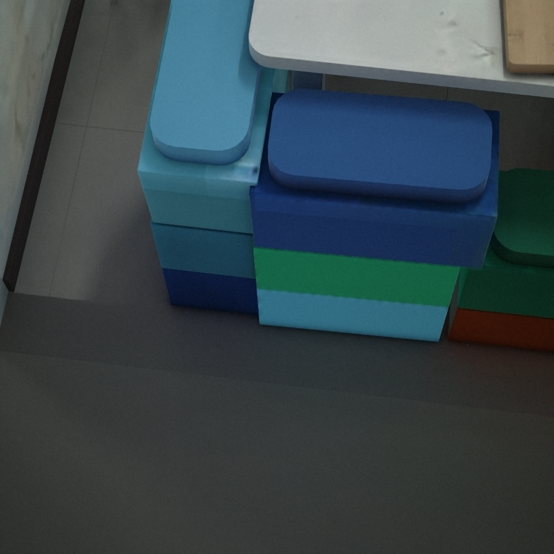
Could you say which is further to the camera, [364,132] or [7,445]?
[7,445]

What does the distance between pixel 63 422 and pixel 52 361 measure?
0.101 meters

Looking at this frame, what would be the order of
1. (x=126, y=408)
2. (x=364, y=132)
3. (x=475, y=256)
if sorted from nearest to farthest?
(x=364, y=132) < (x=475, y=256) < (x=126, y=408)

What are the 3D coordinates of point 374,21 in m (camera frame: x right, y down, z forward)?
(0.121, -0.315, 1.522)

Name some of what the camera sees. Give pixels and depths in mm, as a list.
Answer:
- dark blue block (189, 282): 1853 mm
- teal blue block (211, 245): 1718 mm
- green block (394, 282): 1724 mm
- light blue block (295, 309): 1858 mm

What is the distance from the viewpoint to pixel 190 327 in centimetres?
193.3

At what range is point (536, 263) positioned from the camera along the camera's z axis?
164.3 centimetres

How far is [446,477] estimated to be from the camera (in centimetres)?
183.0

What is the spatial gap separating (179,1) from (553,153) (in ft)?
2.478

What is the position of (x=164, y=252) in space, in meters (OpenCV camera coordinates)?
(-0.161, -0.035, 1.762)

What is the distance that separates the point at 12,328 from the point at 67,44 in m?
0.508

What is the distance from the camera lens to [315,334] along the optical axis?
1.925m

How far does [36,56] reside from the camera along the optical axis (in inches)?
77.50

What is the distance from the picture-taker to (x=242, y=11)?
1.583 metres

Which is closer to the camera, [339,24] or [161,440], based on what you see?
[339,24]

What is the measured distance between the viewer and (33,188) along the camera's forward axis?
2000 mm

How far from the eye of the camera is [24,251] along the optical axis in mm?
1991

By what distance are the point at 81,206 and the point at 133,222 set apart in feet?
0.303
